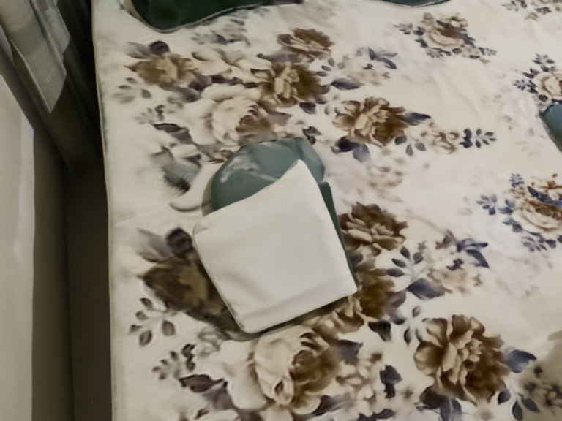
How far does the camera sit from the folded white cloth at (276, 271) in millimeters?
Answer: approx. 969 millimeters
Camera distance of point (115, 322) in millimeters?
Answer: approx. 1012 millimeters
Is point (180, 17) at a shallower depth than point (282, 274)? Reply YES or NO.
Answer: NO
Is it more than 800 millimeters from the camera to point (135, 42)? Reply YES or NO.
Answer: YES
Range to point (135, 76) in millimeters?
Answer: approx. 1359 millimeters
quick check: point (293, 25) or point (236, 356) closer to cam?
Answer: point (236, 356)
